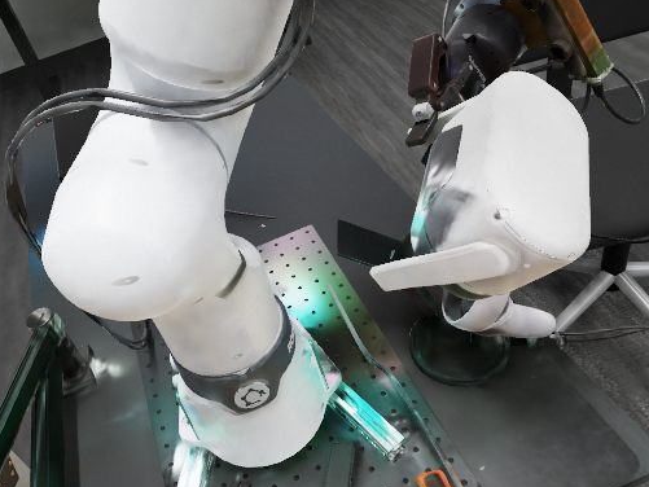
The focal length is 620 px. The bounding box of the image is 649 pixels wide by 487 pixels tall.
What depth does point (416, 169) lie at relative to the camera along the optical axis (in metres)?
2.221

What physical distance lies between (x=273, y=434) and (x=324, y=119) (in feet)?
2.327

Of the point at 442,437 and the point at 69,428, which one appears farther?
the point at 69,428

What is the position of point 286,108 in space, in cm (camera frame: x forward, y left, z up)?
(123.5, 7.6, 27.1)

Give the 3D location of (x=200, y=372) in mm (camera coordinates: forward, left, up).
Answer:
(547, 112, -116)

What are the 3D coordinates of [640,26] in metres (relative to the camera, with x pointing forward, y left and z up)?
(1.476, -0.704, 0.488)

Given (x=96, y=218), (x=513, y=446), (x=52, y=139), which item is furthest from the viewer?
(x=52, y=139)

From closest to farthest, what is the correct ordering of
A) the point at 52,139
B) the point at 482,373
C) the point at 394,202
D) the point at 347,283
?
the point at 482,373, the point at 347,283, the point at 394,202, the point at 52,139

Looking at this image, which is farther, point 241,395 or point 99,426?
point 99,426

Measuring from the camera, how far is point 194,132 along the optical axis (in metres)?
0.425

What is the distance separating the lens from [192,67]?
1.104 feet

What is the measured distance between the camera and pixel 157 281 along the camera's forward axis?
36.8cm

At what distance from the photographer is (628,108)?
4.786 feet

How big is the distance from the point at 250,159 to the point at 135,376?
1.561 feet

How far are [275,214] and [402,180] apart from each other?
124.9 centimetres

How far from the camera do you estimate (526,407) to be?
69.0 cm

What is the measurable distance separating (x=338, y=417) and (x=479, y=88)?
38.3cm

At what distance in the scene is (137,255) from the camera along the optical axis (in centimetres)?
35.6

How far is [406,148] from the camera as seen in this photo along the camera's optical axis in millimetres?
2320

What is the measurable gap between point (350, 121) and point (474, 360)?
1.891m

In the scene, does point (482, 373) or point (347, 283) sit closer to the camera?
point (482, 373)

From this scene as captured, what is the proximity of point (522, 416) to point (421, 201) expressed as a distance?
0.969 ft

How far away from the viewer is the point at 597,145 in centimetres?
138.2
